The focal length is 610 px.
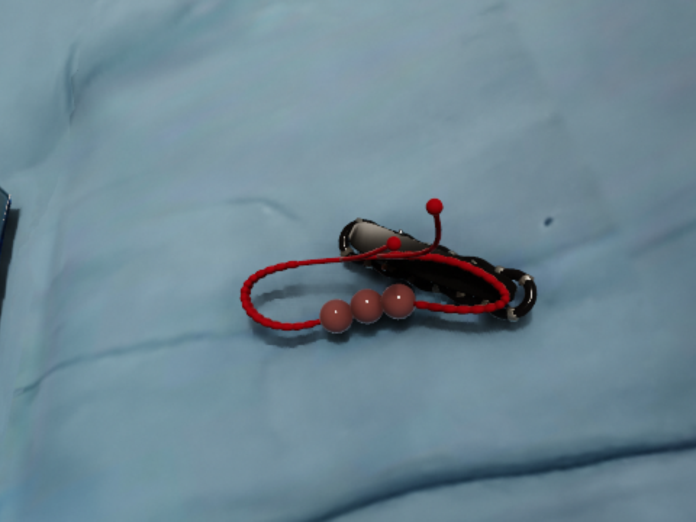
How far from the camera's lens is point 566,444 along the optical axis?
136mm

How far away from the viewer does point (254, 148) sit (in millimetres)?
193

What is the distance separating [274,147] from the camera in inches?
7.51

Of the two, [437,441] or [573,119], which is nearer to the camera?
[437,441]

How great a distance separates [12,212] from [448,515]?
21.7cm

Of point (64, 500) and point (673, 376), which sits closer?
point (673, 376)

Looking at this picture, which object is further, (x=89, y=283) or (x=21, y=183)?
(x=21, y=183)

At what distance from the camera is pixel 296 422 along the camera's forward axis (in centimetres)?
16.2

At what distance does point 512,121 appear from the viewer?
0.169 m

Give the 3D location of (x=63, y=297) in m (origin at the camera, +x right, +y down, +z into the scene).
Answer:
(-0.096, 0.012, 0.203)

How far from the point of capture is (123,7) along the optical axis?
22.9cm

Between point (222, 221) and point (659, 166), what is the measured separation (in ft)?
0.402

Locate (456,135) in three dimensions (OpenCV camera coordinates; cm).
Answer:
(3.1, -3.6, 17.4)

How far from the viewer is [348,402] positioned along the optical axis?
0.159 m

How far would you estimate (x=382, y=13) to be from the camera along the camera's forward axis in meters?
0.192

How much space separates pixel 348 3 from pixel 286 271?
0.298 feet

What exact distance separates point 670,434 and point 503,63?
10.6 cm
